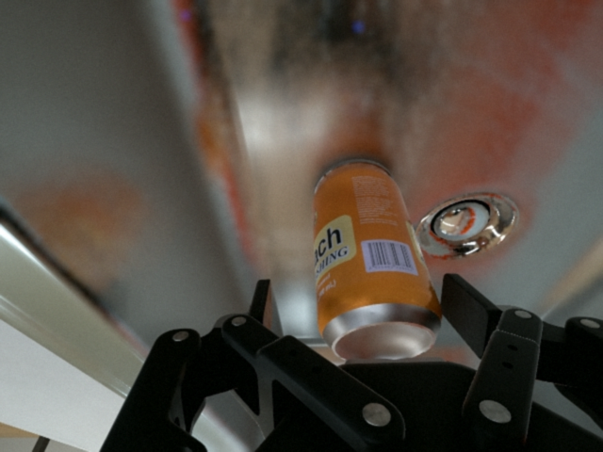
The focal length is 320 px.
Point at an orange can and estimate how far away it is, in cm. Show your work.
Position in the image: (366, 239)
Edge pixels: (314, 262), (422, 257)
Apparent size = √((422 - 314)² + (262 - 257)²) = 108 px
Actual size ≈ 5.1 cm
Distance = focal length · actual size / apparent size = 320 · 5.1 / 108 = 15.1 cm
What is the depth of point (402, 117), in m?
0.172
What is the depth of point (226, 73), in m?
0.155
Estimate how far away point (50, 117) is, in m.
0.080
